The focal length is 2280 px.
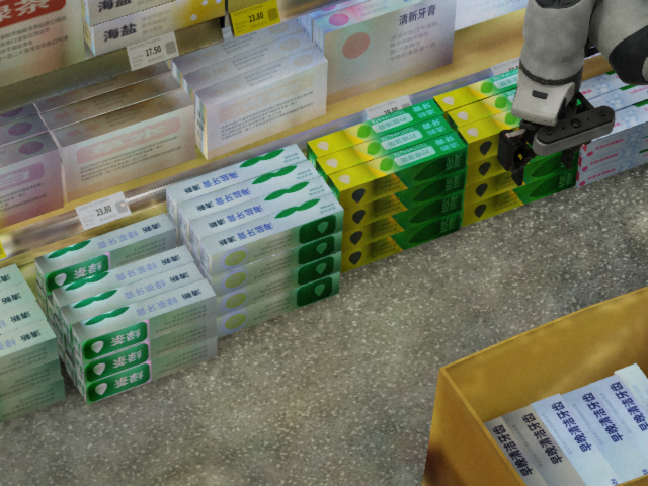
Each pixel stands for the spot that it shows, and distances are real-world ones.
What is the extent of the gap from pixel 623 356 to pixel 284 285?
54.0cm

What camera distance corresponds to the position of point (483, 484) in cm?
316.5

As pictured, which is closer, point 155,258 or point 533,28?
point 533,28

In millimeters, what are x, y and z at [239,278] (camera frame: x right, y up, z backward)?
(-130, -55, -3495)

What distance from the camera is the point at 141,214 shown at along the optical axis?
3.560 metres

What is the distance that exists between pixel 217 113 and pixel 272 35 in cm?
17.9

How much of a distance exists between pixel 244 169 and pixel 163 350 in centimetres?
31.4

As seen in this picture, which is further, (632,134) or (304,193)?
(632,134)

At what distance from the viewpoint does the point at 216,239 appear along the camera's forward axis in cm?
345.2

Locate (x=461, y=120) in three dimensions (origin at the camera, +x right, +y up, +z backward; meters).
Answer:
(0.219, 0.195, -3.635)

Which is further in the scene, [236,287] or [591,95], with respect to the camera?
[591,95]

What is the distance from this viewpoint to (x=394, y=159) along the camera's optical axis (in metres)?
3.575

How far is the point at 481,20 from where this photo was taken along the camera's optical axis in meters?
3.845

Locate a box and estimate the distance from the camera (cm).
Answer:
(572, 429), 329.1 cm

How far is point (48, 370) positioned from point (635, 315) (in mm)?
878

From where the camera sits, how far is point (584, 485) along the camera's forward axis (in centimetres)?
322.1

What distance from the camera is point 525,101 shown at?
10.183 feet

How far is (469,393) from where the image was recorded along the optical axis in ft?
10.734
